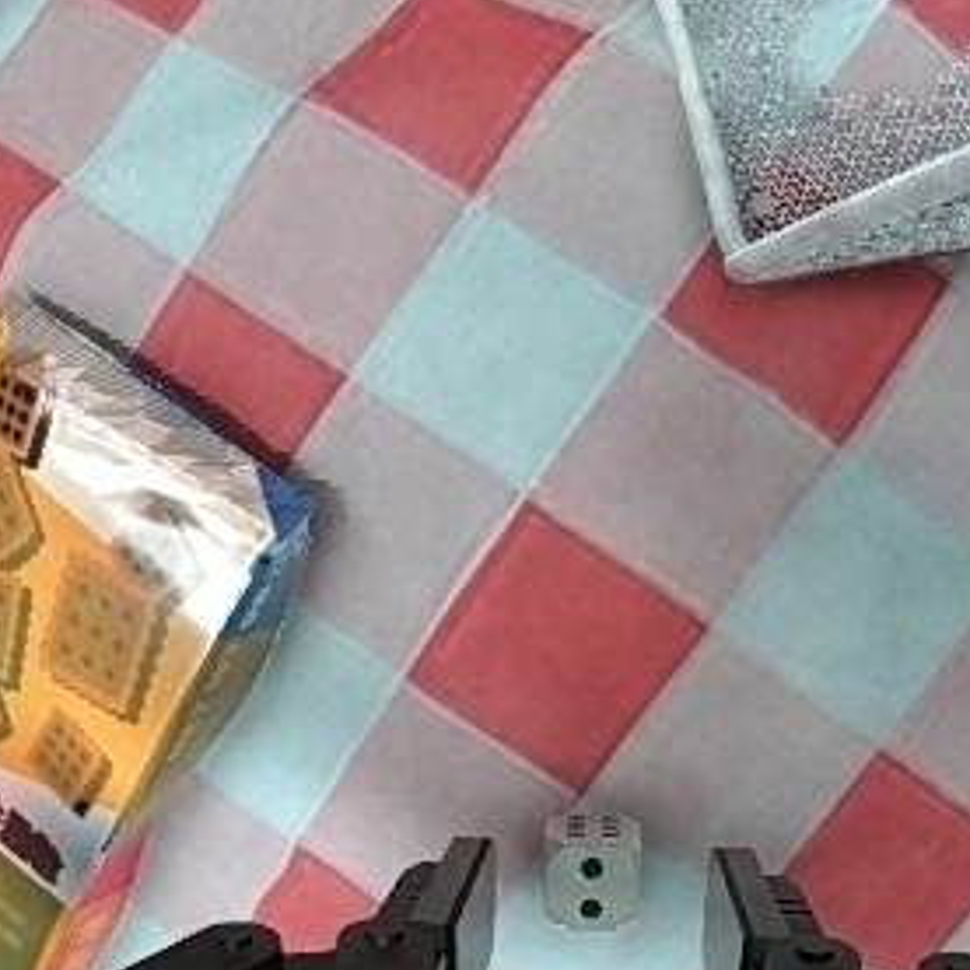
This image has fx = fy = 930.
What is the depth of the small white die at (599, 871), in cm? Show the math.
Physical size ≈ 1.7 cm
Endpoints: (543, 871), (640, 871)
Size in the image = 640 - 543 = 97 px
Depth = focal length × physical size / size in the image = 930 × 1.7 / 97 = 16.3 cm
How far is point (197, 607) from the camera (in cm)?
14.8
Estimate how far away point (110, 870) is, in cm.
16.3
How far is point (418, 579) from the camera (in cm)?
17.0
